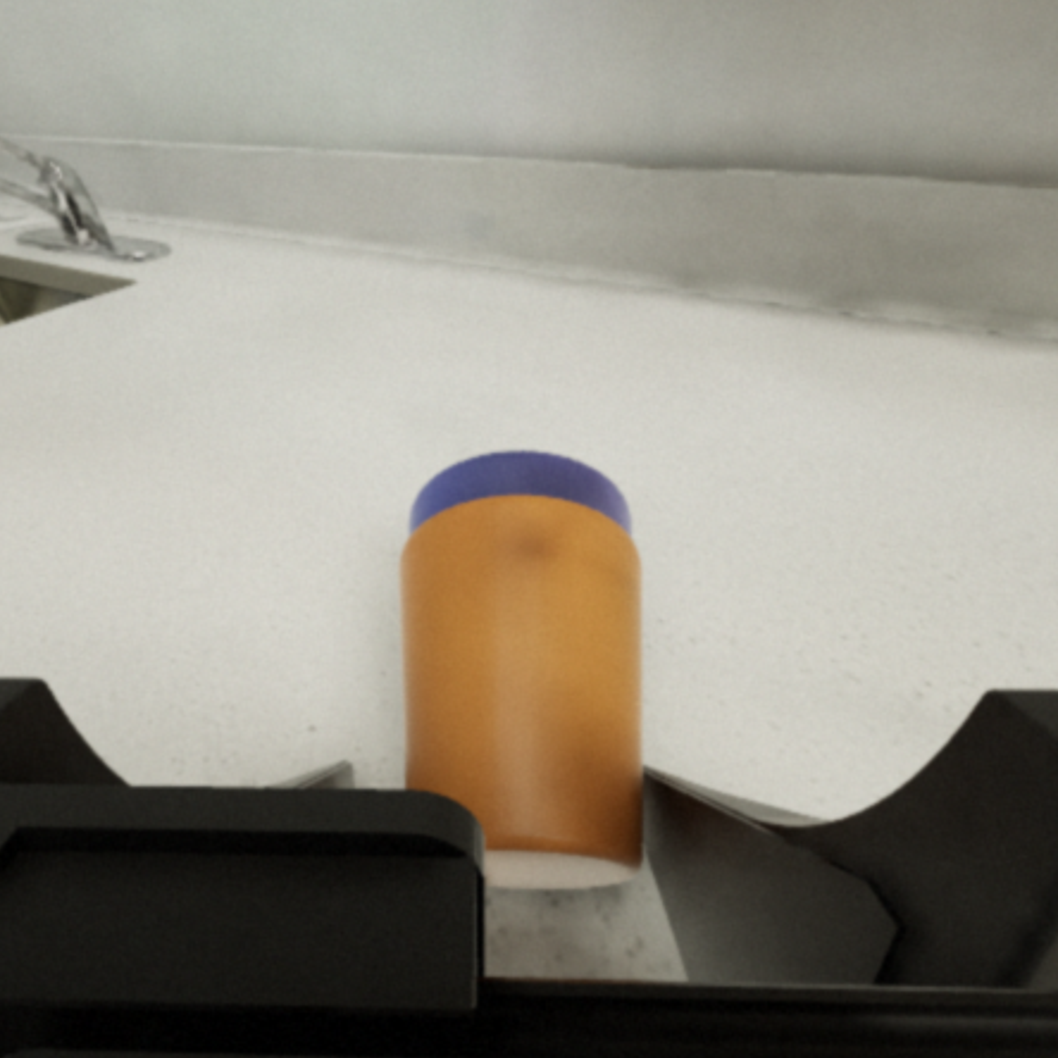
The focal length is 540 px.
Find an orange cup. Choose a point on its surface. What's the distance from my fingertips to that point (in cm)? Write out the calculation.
Where the fingertips would meet: pixel (492, 780), depth ≈ 14.4 cm
Orange cup: pixel (503, 639), depth ≈ 12.6 cm
Forward = object depth − fingertip depth = 12.6 − 14.4 = -1.8 cm
Right of the fingertips ≈ 0.2 cm
Down from the fingertips ≈ -4.2 cm
Distance = √(forward² + right² + down²) = √((-1.8)² + 0.2² + (-4.2)²) = 4.6 cm
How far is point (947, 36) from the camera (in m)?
0.374
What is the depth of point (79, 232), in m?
0.652
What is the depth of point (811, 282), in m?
0.472
